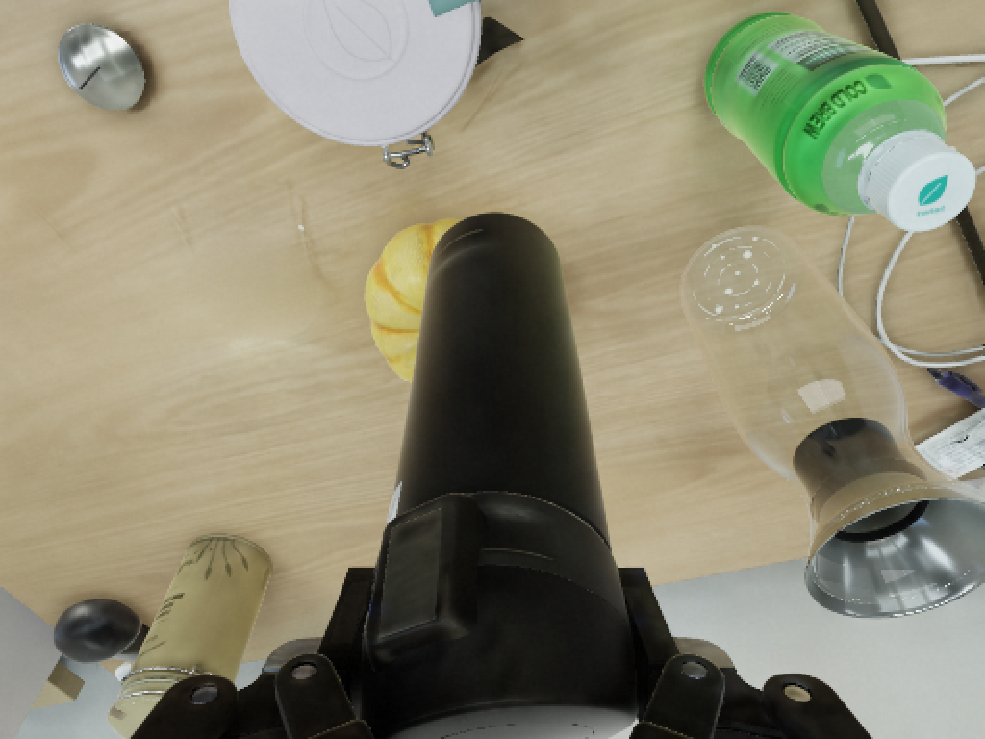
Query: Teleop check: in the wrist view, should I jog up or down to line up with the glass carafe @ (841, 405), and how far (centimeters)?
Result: up by 0.7 centimeters
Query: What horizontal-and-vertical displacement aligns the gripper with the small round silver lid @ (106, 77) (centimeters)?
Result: left by 23.4 centimeters, then up by 17.1 centimeters
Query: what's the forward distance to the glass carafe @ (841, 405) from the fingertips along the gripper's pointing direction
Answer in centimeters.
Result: 13.6 centimeters
